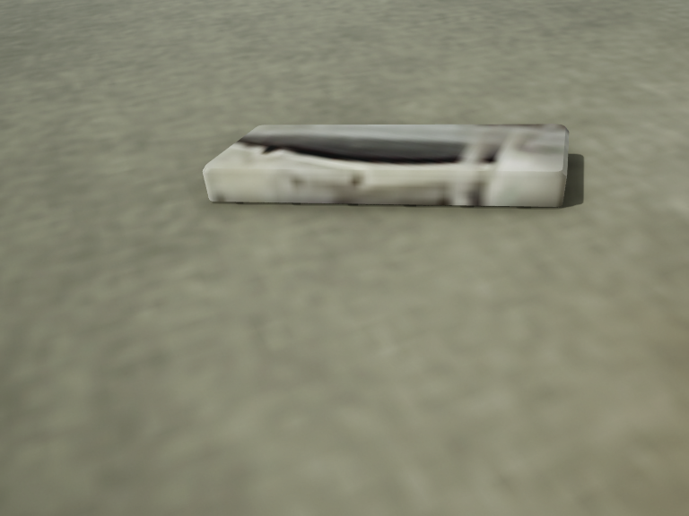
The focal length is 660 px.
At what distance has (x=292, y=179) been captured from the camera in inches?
6.63

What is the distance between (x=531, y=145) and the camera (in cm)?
17.0

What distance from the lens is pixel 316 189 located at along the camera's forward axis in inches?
6.67

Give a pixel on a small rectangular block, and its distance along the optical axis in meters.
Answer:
(398,150), 0.172 meters

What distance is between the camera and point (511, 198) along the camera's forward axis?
16.4cm

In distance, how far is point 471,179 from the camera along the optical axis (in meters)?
0.162

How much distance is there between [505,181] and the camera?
6.36 inches

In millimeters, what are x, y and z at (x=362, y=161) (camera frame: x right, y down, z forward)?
(5, -25, 168)

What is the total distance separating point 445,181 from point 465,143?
1.6 cm

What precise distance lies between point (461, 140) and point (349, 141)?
0.030 meters

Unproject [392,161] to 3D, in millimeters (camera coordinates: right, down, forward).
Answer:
(12, -25, 167)

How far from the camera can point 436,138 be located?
0.177 metres

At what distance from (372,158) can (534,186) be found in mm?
41

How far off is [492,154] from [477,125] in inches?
0.68

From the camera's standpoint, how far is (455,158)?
167 millimetres
